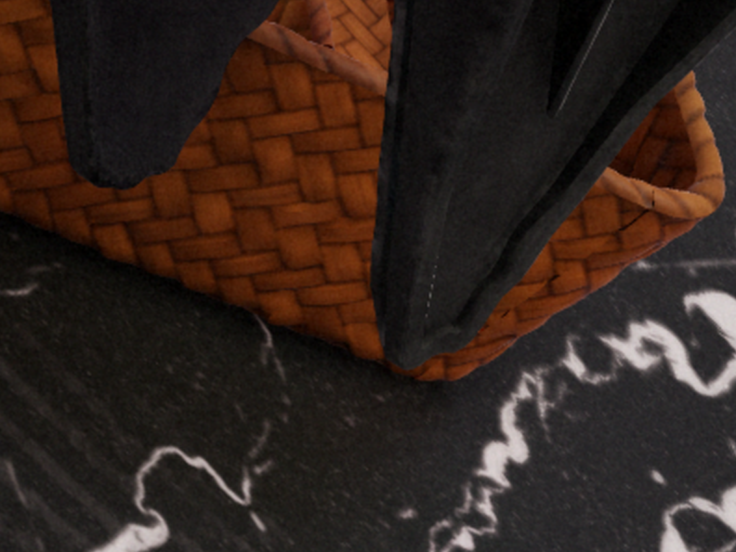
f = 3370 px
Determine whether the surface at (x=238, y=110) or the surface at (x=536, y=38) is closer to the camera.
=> the surface at (x=536, y=38)
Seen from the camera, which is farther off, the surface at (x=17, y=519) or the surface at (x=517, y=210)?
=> the surface at (x=17, y=519)
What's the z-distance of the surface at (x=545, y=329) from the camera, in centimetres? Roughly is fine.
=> about 66 cm
